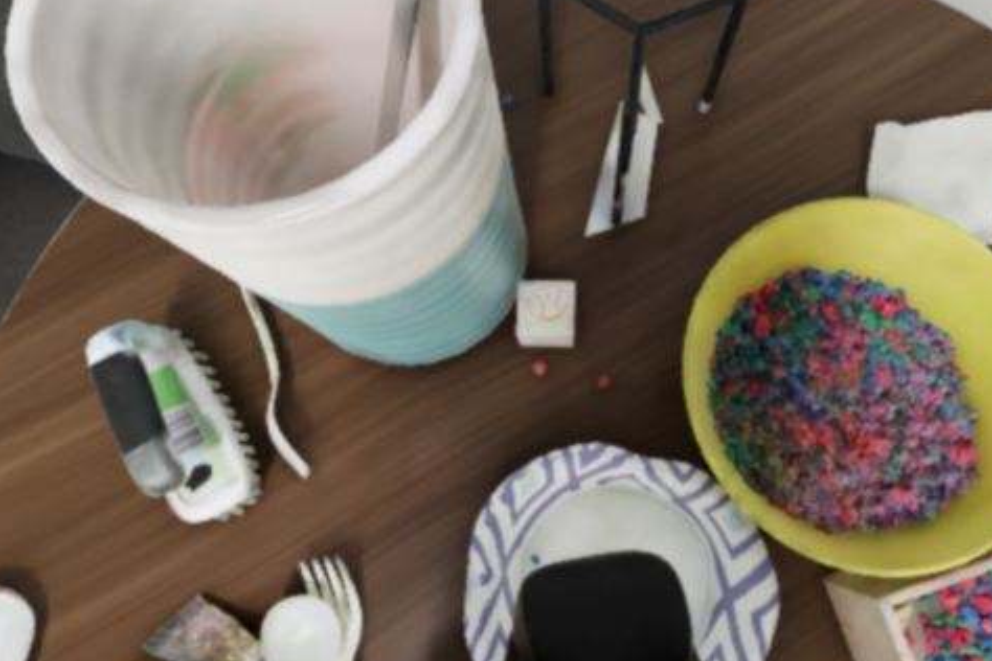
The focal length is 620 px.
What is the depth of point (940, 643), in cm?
31.0
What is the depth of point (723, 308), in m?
0.315
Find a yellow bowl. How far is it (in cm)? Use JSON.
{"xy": [967, 272], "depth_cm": 30.6}
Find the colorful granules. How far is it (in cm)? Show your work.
Location: (783, 383)
Endpoints: (802, 267), (877, 528)
Span in the image = √((877 - 802)² + (528 - 267)²) = 272 px
Physical span ≈ 13.9 cm
Depth = focal length × physical span / span in the image = 620 × 13.9 / 272 = 31.7 cm
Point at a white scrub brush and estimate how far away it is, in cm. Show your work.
Location: (199, 480)
Endpoints: (125, 322), (220, 518)
Span in the image = √((220 - 125)² + (518 - 322)²) = 218 px
Physical span ≈ 10.5 cm
Depth = focal length × physical span / span in the image = 620 × 10.5 / 218 = 29.9 cm
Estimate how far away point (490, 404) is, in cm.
34.3
